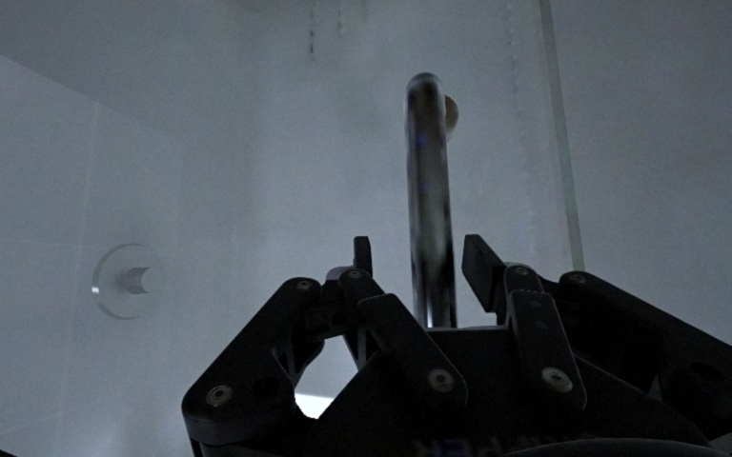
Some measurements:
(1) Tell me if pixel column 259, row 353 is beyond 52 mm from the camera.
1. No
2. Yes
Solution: 2
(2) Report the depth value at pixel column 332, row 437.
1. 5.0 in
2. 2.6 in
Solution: 2
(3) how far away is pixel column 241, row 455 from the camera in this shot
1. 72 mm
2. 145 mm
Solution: 1
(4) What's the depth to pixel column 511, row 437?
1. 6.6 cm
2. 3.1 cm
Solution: 1
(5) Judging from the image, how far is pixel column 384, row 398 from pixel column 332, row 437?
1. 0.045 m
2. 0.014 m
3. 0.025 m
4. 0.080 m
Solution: 2
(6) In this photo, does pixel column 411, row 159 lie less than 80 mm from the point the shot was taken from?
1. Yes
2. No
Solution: 2
